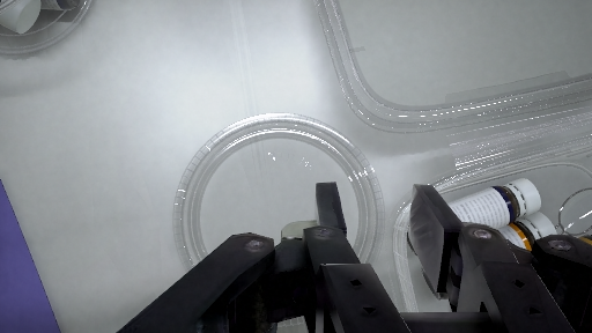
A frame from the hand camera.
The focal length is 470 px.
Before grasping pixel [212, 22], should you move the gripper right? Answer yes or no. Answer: no
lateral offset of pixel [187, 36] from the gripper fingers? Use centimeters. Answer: left by 8.9cm
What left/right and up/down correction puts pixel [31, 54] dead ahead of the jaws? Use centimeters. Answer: left by 17.9cm, then up by 4.1cm
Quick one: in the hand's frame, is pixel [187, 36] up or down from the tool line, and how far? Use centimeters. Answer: up by 5.1cm
